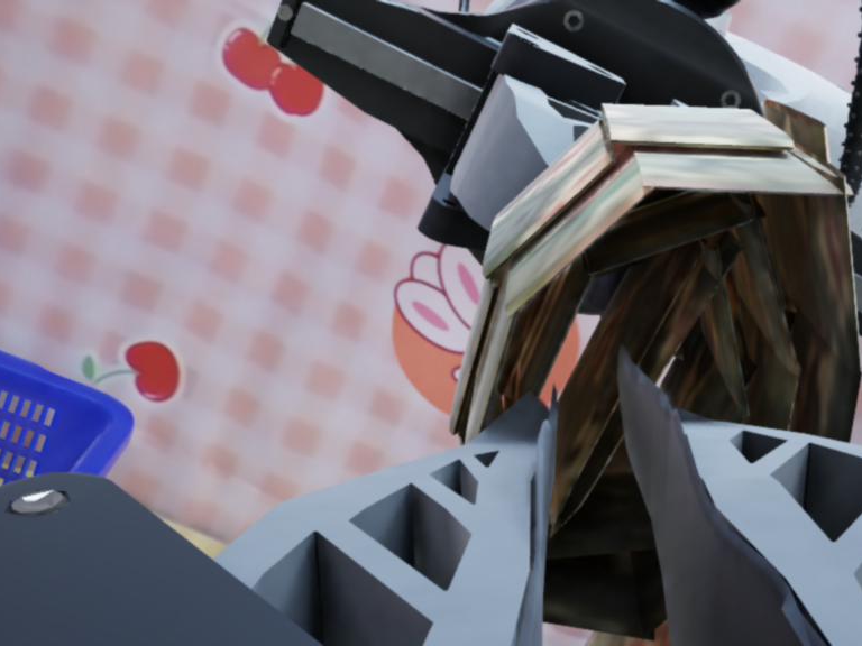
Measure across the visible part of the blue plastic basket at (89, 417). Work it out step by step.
Actual span ~ 7.1 cm
Edges: (1, 477), (42, 367)
Span in pixels = sqrt((42 - 1)**2 + (477 - 367)**2) = 117 px
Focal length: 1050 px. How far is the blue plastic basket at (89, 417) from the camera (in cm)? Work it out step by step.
Depth = focal length * actual span / span in pixels = 1050 * 7.1 / 117 = 63.7 cm
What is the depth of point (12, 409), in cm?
71.4
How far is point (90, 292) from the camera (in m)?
0.702
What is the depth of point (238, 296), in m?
0.695
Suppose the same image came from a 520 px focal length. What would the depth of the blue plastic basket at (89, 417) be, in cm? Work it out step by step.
Depth = focal length * actual span / span in pixels = 520 * 7.1 / 117 = 31.6 cm
